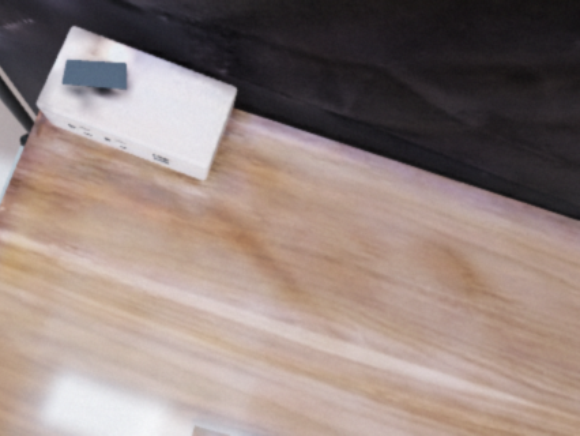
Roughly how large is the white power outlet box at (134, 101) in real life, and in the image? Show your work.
Real span ≈ 13.9 cm
Endpoints: (51, 70), (223, 135)
Span in pixels = √((223 - 51)² + (135 - 70)²) = 184 px
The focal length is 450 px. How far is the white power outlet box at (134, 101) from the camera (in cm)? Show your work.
Distance = focal length × real span / span in pixels = 450 × 13.9 / 184 = 34.0 cm
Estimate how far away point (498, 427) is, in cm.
38.4
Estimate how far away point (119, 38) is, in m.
0.431
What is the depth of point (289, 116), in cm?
46.6
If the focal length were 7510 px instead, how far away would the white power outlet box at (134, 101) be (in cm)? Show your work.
Distance = focal length × real span / span in pixels = 7510 × 13.9 / 184 = 567.3 cm
